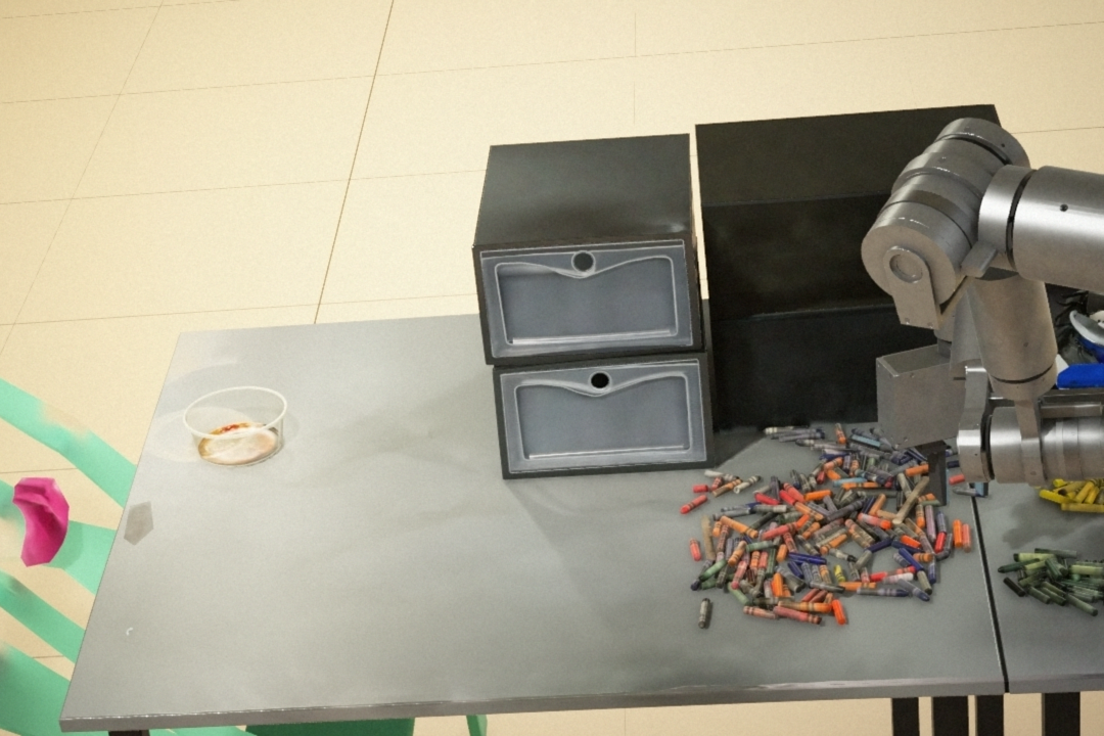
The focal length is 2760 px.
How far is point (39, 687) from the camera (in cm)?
312.4
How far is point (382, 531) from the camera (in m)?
3.030
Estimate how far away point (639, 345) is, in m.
3.011
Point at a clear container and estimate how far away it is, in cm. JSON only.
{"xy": [223, 435], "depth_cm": 316.2}
